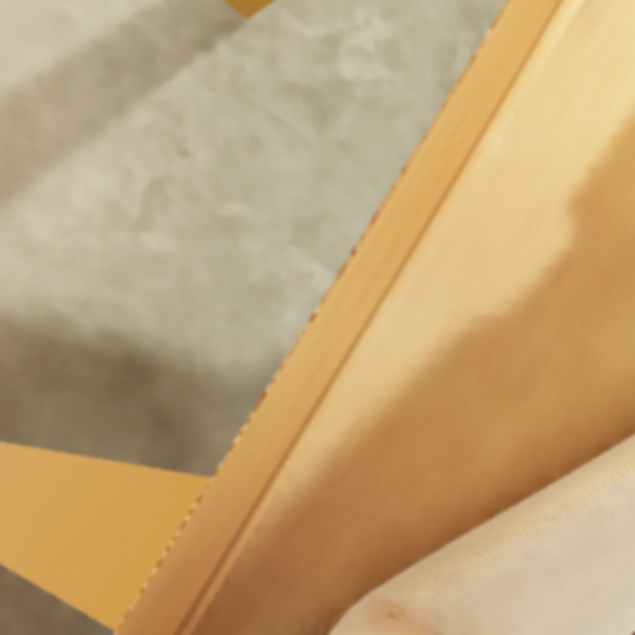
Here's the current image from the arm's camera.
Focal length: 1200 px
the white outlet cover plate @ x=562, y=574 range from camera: 0.156 meters
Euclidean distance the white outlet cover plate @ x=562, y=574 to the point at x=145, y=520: 0.156 meters
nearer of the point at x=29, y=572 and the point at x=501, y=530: the point at x=501, y=530
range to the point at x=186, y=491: 0.282 meters
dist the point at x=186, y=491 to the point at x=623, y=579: 0.143 meters
